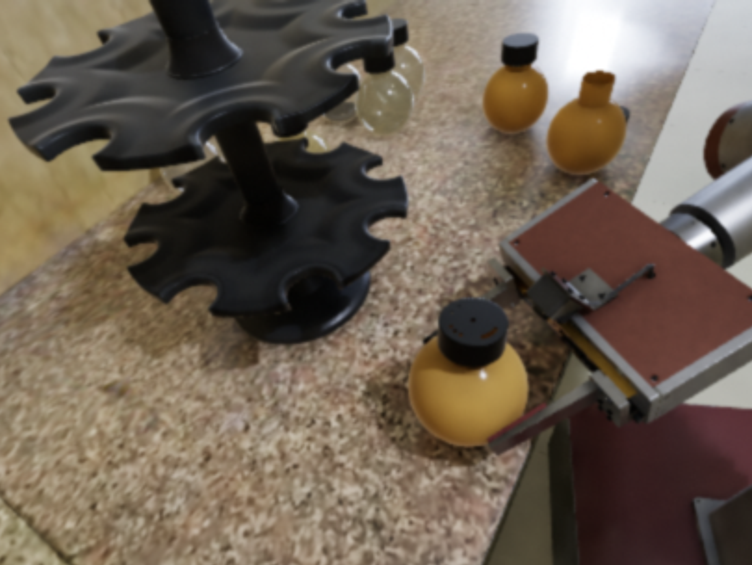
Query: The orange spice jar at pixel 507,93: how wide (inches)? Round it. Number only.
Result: 3
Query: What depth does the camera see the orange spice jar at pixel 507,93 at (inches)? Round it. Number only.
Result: 21
